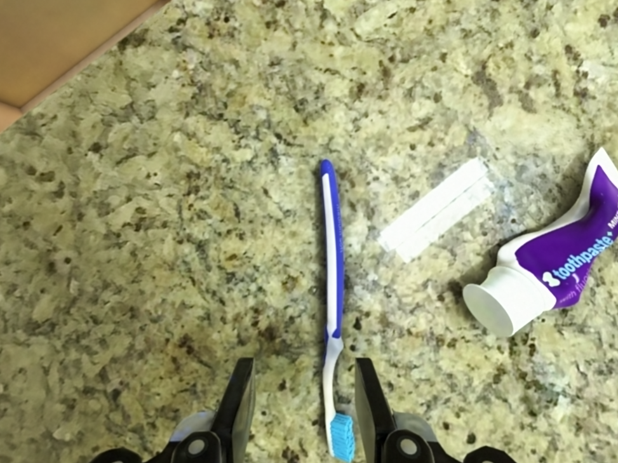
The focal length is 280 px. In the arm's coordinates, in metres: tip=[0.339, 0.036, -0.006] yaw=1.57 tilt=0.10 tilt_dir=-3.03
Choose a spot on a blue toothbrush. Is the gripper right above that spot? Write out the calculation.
Blue toothbrush: pixel (339, 431)
Spot straight below the gripper: (307, 319)
Error right in the picture ~ 0.019 m
Error up in the picture ~ -0.058 m
Picture right, in the arm's axes = (cos(yaw), sin(yaw)) = (cos(1.57), sin(1.57)) = (0.001, 1.000)
Picture up, in the arm's axes = (-sin(yaw), cos(yaw)) = (-1.000, 0.001)
Move = error right * picture right + error up * picture up = 0.019 * (0.001, 1.000) + (-0.058) * (-1.000, 0.001) = (0.058, 0.019) m
Target = tip + move = (0.339, 0.036) + (0.058, 0.019) = (0.397, 0.055) m
Length of the move = sqrt(0.058**2 + 0.019**2) = 0.061 m
Lined up (within 0.02 m)? 0.061 >= 0.02, so no
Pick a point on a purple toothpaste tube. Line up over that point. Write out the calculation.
Purple toothpaste tube: pixel (521, 284)
Spot straight below the gripper: (307, 319)
Error right in the picture ~ 0.118 m
Error up in the picture ~ 0.030 m
Picture right, in the arm's axes = (cos(yaw), sin(yaw)) = (cos(1.57), sin(1.57)) = (0.001, 1.000)
Picture up, in the arm's axes = (-sin(yaw), cos(yaw)) = (-1.000, 0.001)
Move = error right * picture right + error up * picture up = 0.118 * (0.001, 1.000) + 0.030 * (-1.000, 0.001) = (-0.030, 0.118) m
Target = tip + move = (0.339, 0.036) + (-0.030, 0.118) = (0.309, 0.154) m
Length of the move = sqrt((-0.030)**2 + 0.118**2) = 0.122 m
Already lined up (within 0.02 m)? 0.122 >= 0.02, so no
